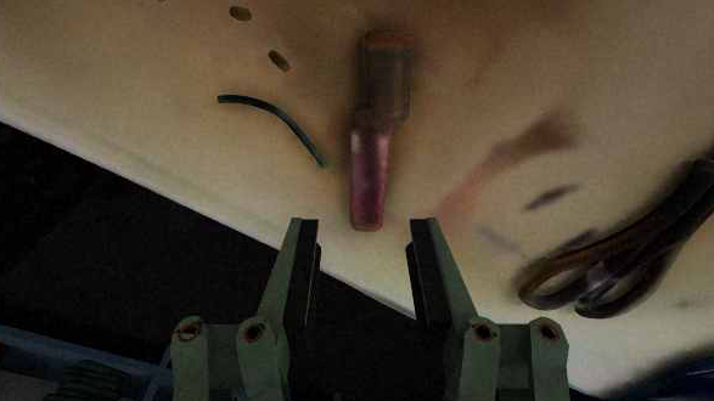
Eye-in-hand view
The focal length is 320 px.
Compared to the scissors at (700, 186), how much farther from the lens is the spot at (618, 265) in meters? Just the number.
=> 0.037
what depth is the spot at (704, 387) at
In meters, please. Just the number.
=> 0.278
Estimate depth: the spot at (468, 52). In meters, please. Just the number.
=> 0.125
Can you estimate how far the scissors at (700, 186) is from the spot at (618, 265) in meters? Just the number.
=> 0.059
The spot at (515, 269) is it farther from camera than the spot at (305, 196)? Answer yes or no.
=> Yes
is the camera less than 0.28 meters away from the spot at (279, 204)
Answer yes or no.
=> Yes
Estimate how far from the lens the spot at (82, 97) is. In meters, please. Just the number.
=> 0.136
